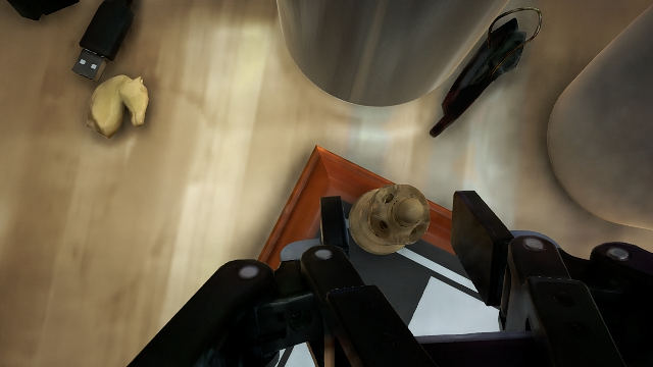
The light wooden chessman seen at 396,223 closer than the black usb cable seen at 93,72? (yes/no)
Yes.
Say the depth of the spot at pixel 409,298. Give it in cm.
Estimated at 20.6 centimeters.
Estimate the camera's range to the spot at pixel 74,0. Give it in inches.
Roughly 9.5 inches.
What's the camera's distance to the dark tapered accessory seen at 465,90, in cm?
I'd estimate 23.5 centimeters.
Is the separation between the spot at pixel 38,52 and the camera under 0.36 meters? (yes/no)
Yes.
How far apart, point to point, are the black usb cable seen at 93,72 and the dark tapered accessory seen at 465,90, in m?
roughly 0.179 meters
